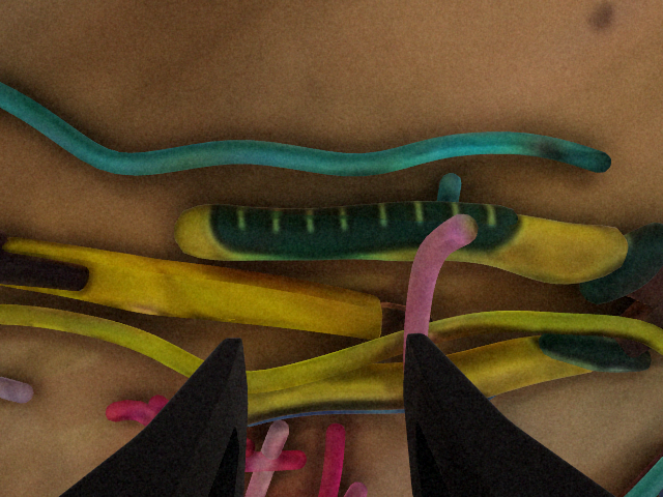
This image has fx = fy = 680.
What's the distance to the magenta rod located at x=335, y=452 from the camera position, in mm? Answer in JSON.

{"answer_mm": 227}

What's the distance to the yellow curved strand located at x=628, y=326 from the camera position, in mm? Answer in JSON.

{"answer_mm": 199}

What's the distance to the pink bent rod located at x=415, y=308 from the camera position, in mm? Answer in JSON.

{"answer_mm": 178}

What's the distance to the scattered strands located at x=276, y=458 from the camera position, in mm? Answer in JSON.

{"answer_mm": 227}

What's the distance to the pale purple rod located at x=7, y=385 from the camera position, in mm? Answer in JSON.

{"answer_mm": 220}

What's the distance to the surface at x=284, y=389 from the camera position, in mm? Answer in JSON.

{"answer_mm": 211}

